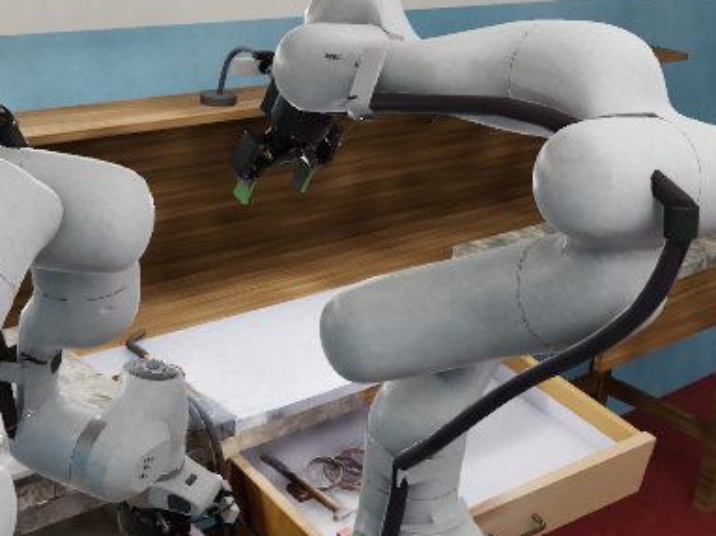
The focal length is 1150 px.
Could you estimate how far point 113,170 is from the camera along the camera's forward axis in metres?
1.04

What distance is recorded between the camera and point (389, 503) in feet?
4.08

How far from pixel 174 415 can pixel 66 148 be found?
0.79 meters

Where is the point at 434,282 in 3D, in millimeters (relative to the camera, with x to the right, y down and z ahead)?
(75, 14, 1133)

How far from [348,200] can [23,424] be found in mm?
1293

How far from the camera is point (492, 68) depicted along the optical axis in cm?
106.3

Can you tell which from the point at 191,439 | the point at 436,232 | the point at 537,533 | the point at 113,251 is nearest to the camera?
the point at 113,251

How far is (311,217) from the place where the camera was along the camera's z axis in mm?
2471

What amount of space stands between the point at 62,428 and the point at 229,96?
0.96 meters

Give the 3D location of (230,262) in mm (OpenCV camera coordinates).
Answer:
(-260, -12, 2359)

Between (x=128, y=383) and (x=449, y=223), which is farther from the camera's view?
(x=449, y=223)

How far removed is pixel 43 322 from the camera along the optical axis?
3.940 feet

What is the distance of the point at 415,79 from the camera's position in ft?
3.60

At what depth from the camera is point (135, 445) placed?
4.325ft

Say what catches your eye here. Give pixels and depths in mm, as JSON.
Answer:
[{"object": "hammer", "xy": [337, 510], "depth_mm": 1769}]

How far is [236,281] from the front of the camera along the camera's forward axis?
2.29 metres

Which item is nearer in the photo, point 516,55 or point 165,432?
point 516,55

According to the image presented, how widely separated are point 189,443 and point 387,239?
39.69 inches
